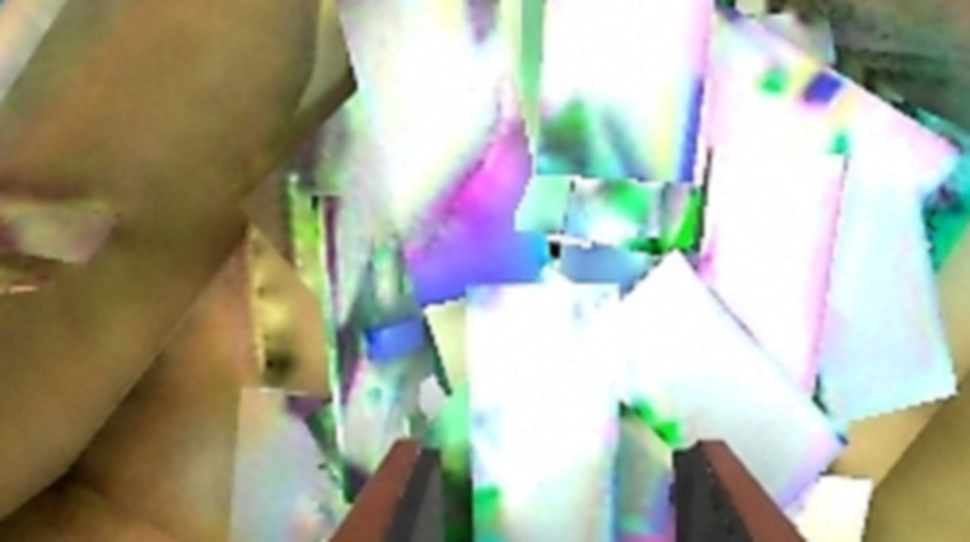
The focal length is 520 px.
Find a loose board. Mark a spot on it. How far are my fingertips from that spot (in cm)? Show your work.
Where the fingertips would meet: pixel (559, 518), depth ≈ 8.4 cm
Loose board: pixel (534, 498), depth ≈ 9.8 cm
Forward = object depth − fingertip depth = 9.8 − 8.4 = 1.4 cm
Right of the fingertips ≈ -0.4 cm
Down from the fingertips ≈ 0.3 cm
Distance = √(forward² + right² + down²) = √(1.4² + (-0.4)² + 0.3²) = 1.5 cm
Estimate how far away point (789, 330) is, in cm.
10.8
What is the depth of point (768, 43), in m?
0.102
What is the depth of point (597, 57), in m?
0.084
